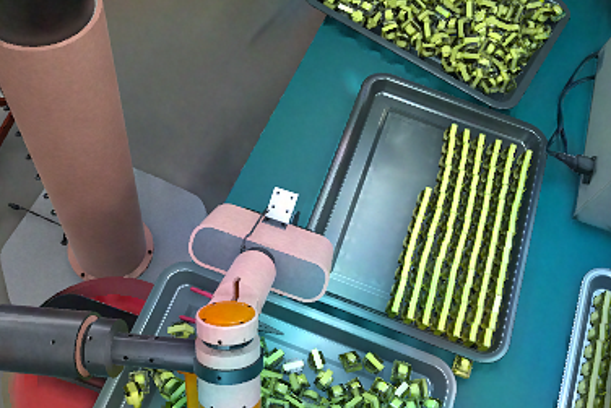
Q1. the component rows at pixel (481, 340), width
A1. roughly 119mm

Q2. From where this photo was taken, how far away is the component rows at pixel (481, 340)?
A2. roughly 775mm

